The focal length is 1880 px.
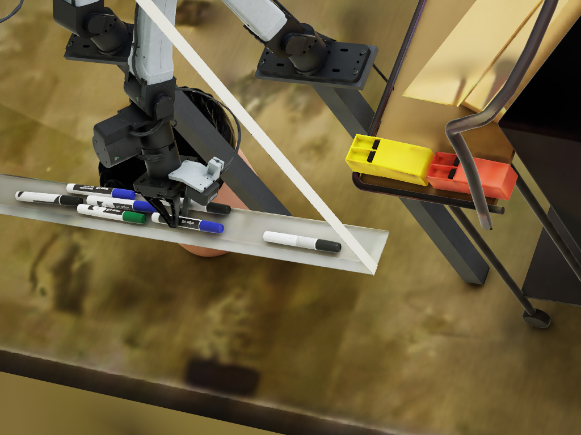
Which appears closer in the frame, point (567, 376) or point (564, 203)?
point (564, 203)

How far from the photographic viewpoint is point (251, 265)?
404.9 cm

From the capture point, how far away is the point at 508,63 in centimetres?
291.7

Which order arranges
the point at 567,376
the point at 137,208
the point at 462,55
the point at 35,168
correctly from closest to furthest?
the point at 462,55 → the point at 137,208 → the point at 567,376 → the point at 35,168

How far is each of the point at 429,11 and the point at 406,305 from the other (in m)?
0.813

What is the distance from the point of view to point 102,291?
4.192 metres

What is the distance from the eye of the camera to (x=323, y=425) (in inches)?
148.69

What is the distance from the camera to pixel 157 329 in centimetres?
407.4

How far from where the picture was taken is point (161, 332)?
13.338 ft

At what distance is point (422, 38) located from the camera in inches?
125.71

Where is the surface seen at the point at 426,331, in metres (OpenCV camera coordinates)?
(0.274, 0.230, 3.778)

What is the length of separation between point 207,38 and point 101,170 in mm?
593

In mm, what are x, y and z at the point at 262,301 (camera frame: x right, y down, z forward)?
(-58, 178, 3990)

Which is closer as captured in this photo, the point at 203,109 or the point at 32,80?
the point at 203,109

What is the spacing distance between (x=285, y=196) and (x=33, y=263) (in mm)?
641

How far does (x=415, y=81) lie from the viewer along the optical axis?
9.764ft

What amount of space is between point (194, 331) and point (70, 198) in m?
0.860

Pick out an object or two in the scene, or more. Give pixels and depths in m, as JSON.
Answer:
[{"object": "blue marker", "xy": [109, 191], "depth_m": 3.204}, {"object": "black marker", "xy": [40, 197], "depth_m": 3.267}, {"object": "green marker", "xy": [84, 209], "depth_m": 3.210}, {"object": "yellow slotted block", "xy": [366, 149], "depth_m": 3.062}]
